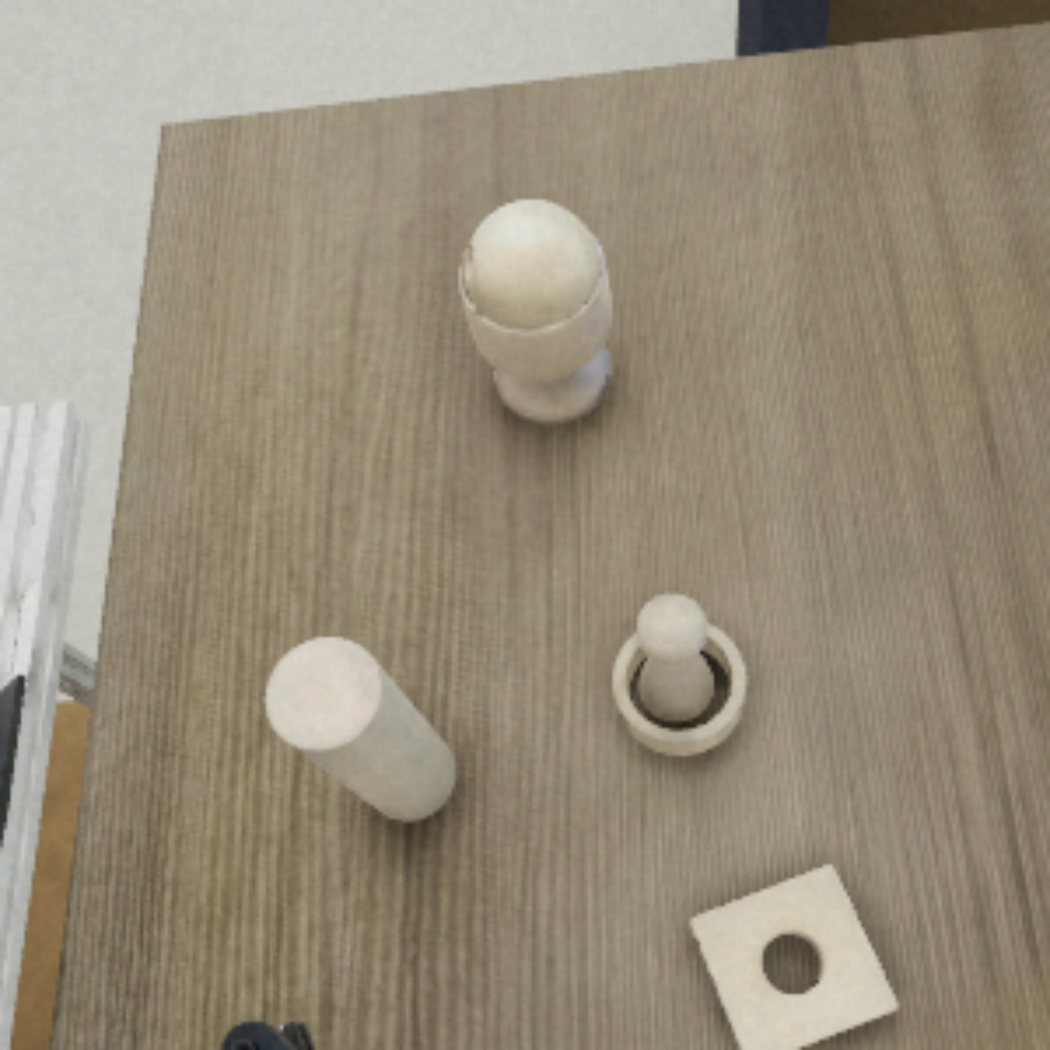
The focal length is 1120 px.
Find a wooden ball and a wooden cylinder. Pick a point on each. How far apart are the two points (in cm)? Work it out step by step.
Wooden ball: at (512, 281), depth: about 33.4 cm
Wooden cylinder: at (362, 750), depth: about 27.8 cm
Offset in the image plane: about 13.8 cm
Depth offset = 33.4 - 27.8 = 5.6 cm
Distance = sqrt(offset in the image plane^2 + depth offset^2) = sqrt(13.8^2 + 5.6^2) = 14.9 cm
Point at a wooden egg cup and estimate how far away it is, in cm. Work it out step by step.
Position in the image: (561, 358)
Edges: (476, 343), (608, 329)
Apparent size = sqrt((608 - 476)^2 + (343 - 329)^2) = 133 px
Real size: about 4.3 cm
Distance = focal length * real size / apparent size = 1120 * 4.3 / 133 = 36.2 cm
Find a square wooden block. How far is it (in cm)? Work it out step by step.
Position in the image: (862, 999)
Edges: (763, 889), (823, 1039)
Apparent size = sqrt((823 - 763)^2 + (1039 - 889)^2) = 162 px
Real size: about 4.3 cm
Distance = focal length * real size / apparent size = 1120 * 4.3 / 162 = 29.7 cm
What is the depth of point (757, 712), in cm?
35.6
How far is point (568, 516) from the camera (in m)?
0.386
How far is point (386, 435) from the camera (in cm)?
40.4
